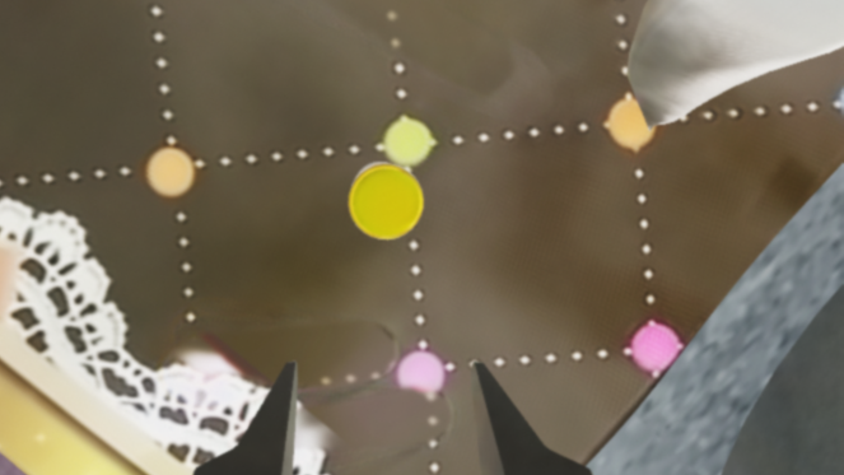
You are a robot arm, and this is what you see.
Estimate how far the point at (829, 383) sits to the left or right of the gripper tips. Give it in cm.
Right 22.2 cm
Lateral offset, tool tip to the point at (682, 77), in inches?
Right 2.4 in
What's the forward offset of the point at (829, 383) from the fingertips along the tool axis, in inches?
7.7 in
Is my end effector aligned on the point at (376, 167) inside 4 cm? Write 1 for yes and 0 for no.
1
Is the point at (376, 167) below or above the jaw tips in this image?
Above
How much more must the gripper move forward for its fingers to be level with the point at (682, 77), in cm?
4.4 cm
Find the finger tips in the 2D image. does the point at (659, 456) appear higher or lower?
Lower
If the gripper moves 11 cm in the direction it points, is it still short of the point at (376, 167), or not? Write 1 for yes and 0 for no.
0
